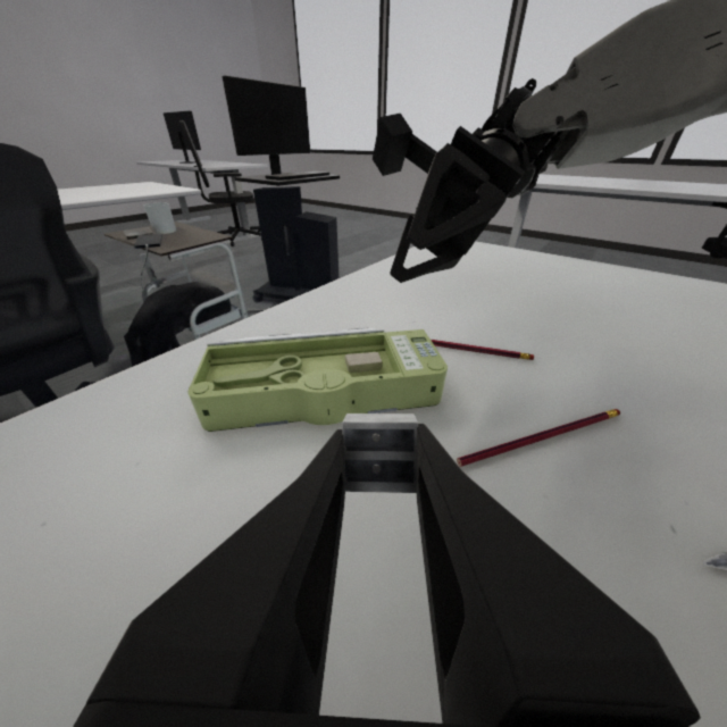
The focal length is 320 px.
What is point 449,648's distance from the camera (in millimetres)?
77

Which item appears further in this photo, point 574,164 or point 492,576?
point 574,164

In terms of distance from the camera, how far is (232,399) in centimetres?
29.1

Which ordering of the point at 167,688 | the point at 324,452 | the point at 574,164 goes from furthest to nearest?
the point at 574,164 → the point at 324,452 → the point at 167,688

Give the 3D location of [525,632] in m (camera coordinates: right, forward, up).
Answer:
(0.020, 0.039, -0.033)

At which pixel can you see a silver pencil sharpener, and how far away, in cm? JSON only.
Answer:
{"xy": [386, 465], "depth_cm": 10.6}

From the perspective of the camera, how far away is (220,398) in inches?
11.36

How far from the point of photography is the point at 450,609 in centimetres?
8.1

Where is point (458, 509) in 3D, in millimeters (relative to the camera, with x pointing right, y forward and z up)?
(19, 63, -29)

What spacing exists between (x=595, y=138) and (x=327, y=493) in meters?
0.41

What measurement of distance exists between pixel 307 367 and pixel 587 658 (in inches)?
12.95

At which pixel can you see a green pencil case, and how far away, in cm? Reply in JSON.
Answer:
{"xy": [400, 351], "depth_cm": 34.7}

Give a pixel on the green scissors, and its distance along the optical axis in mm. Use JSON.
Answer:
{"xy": [278, 376], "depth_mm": 327}

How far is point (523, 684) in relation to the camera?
3.5 centimetres

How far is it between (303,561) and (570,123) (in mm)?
409

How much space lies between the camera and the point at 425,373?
1.036 ft

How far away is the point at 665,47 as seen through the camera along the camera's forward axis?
26.8 centimetres

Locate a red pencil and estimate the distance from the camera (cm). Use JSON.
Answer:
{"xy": [541, 434], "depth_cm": 30.0}

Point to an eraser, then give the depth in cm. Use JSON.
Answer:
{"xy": [364, 364], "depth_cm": 33.8}

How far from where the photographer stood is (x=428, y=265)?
0.30 metres

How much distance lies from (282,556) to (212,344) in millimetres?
341

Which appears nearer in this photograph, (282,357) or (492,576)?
(492,576)
